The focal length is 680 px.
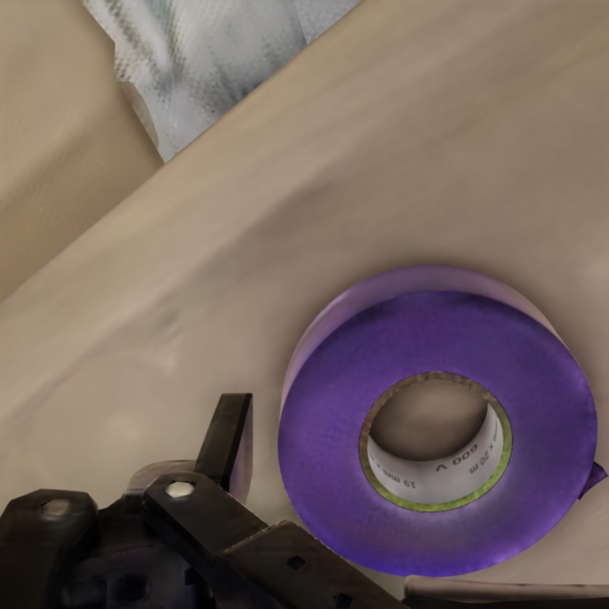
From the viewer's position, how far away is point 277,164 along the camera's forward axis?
6.16 inches

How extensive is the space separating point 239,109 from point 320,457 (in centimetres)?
8.1

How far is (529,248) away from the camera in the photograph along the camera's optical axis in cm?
16.0

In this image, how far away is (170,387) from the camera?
0.173 meters

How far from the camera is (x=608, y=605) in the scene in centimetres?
9.1

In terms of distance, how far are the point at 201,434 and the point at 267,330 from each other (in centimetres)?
3.4

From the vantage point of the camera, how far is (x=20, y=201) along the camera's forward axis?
1.030 feet

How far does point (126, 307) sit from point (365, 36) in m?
0.085

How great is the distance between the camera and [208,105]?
11.09 inches

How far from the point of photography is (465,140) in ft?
0.503

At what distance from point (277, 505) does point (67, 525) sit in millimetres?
88

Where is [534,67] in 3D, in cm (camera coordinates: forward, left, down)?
(14.8, -5.0, -5.2)

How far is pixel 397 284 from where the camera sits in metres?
0.150

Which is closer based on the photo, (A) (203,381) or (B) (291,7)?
(A) (203,381)

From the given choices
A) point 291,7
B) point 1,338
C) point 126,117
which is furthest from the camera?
point 126,117

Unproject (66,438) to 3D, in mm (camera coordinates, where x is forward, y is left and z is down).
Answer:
(179, 63, 35)

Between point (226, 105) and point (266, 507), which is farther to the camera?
point (226, 105)
